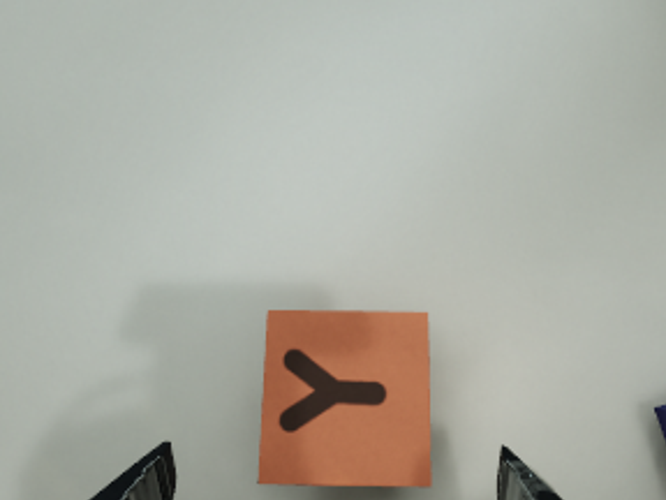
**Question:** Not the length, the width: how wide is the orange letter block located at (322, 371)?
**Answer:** 49 mm

